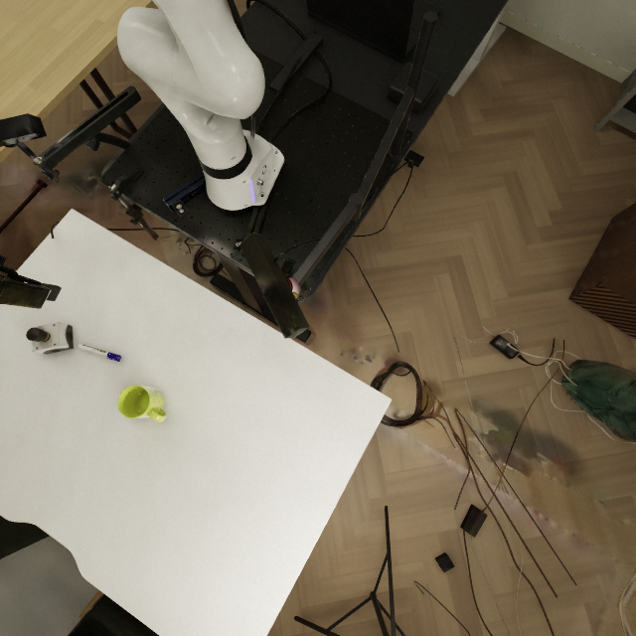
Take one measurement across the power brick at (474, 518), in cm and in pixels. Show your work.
Physical size ~ 11.1 cm
Edges: (467, 531), (479, 509)
Size in the image = sqrt((479 - 467)**2 + (531 - 509)**2) = 25 px
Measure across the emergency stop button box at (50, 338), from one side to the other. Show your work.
Physical size ~ 8.4 cm
Edges: (47, 324), (53, 352)
Size in the image = sqrt((53 - 47)**2 + (352 - 324)**2) = 29 px
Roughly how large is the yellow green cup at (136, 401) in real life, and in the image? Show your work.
Physical size ~ 11.7 cm
Edges: (118, 399), (163, 405)
Size in the image = sqrt((163 - 118)**2 + (405 - 399)**2) = 45 px
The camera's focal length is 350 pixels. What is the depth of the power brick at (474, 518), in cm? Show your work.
Depth = focal length * physical size / size in the image = 350 * 11.1 / 25 = 155.4 cm
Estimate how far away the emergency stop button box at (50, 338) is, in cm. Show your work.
Depth = focal length * physical size / size in the image = 350 * 8.4 / 29 = 101.4 cm
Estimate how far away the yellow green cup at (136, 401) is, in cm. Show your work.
Depth = focal length * physical size / size in the image = 350 * 11.7 / 45 = 91.0 cm
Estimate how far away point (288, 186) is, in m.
0.97
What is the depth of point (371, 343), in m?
1.80
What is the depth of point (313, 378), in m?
1.04
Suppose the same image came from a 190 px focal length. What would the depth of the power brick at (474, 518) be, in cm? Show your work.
Depth = focal length * physical size / size in the image = 190 * 11.1 / 25 = 84.4 cm
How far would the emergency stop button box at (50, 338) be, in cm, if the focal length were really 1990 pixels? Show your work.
Depth = focal length * physical size / size in the image = 1990 * 8.4 / 29 = 576.4 cm
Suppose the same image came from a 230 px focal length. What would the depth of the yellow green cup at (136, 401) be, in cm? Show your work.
Depth = focal length * physical size / size in the image = 230 * 11.7 / 45 = 59.8 cm
